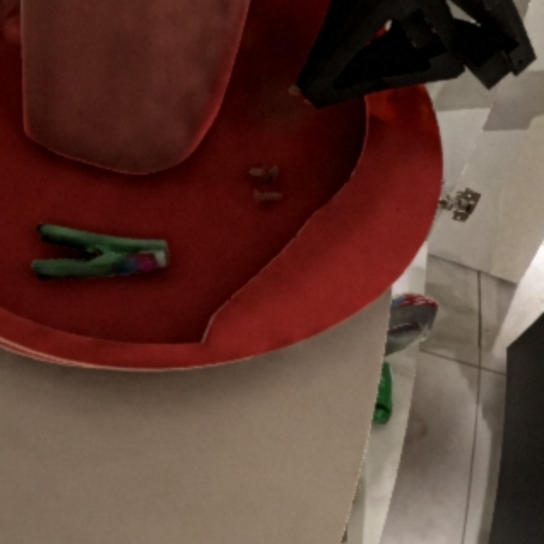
| range to the spot at pixel (125, 187) | 24.6 cm |
| the spot at pixel (320, 216) z distance from camera | 19.9 cm |
| nearer to lens (the spot at pixel (23, 24) / the spot at pixel (247, 127)) | The spot at pixel (23, 24) |
| measured depth of the green clothes peg located at (112, 264) | 20.7 cm |
| distance the green clothes peg located at (112, 264) to the spot at pixel (247, 127) | 13.3 cm |
| the spot at pixel (394, 216) depth estimate | 21.0 cm |
